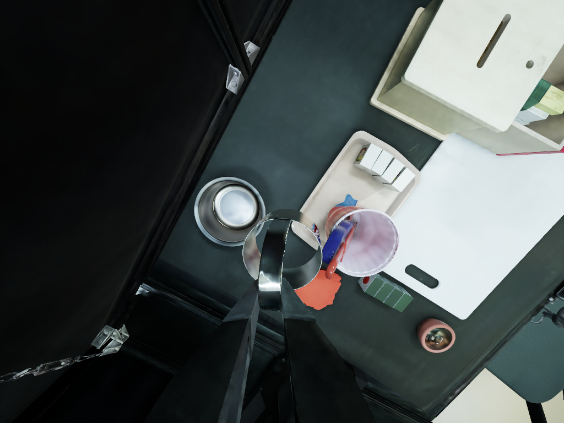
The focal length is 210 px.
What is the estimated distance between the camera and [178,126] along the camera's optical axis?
27.5 centimetres

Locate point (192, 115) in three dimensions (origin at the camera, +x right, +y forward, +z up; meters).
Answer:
(-0.127, 0.292, 0.135)

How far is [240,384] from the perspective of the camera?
8.4cm

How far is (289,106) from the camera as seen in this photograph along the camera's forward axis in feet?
1.168

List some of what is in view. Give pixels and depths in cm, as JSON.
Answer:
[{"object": "white block", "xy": [392, 173], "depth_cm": 33.8}, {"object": "metal bowl", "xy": [227, 213], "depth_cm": 39.7}, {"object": "small reddish brown bowl", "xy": [434, 342], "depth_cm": 43.0}, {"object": "small silver container", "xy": [268, 273], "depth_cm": 10.3}]

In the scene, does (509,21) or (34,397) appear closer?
(509,21)

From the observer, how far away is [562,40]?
0.237 metres

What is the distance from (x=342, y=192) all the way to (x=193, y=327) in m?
0.432

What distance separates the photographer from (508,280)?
1.373 ft

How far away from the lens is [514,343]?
0.642 meters

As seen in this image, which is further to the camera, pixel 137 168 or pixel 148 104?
pixel 137 168

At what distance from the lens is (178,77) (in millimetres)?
224

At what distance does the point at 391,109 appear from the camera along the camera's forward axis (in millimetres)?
346

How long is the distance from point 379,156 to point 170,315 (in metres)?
0.524

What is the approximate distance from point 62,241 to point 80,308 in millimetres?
169

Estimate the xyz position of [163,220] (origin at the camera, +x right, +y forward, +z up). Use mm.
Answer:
(-220, 383, -17)

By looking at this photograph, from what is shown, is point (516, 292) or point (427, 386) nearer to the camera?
point (516, 292)

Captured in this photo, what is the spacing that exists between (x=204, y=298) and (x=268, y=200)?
0.836 feet
